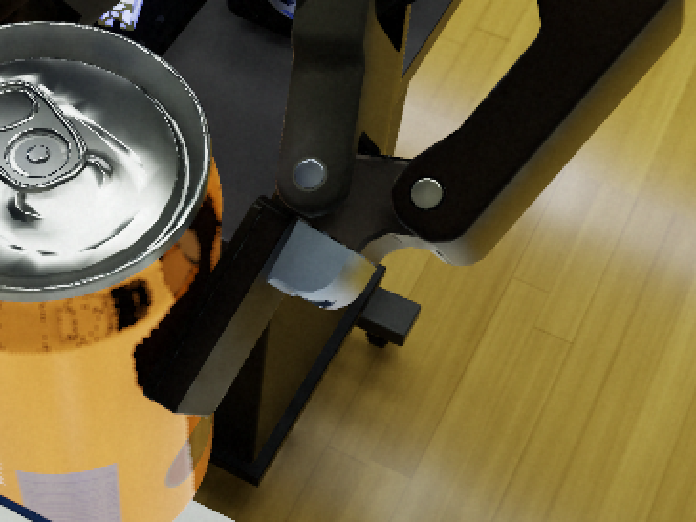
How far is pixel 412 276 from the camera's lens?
1.955 m

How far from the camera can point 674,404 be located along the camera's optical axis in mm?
1879

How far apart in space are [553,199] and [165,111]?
6.134 ft

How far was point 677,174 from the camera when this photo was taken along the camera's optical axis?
211.9cm

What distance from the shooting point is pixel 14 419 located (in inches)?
8.83

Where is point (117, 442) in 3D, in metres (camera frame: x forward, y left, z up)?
(0.237, 0.040, -0.031)

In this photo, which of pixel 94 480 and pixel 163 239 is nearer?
pixel 163 239

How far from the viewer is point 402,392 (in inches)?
72.53

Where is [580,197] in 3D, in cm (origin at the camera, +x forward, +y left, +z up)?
(207.2, -34.2, 9.3)

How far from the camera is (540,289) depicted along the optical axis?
196.6 centimetres

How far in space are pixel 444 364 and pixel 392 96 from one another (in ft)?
5.392

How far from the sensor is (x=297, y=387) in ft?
5.486

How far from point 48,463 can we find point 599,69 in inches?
4.44

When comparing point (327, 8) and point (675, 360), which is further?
point (675, 360)

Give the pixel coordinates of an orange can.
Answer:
(52, 153)

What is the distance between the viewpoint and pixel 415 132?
2.113m

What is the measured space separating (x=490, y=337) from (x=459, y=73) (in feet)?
1.609

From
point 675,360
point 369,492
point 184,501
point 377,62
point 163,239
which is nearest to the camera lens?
point 163,239
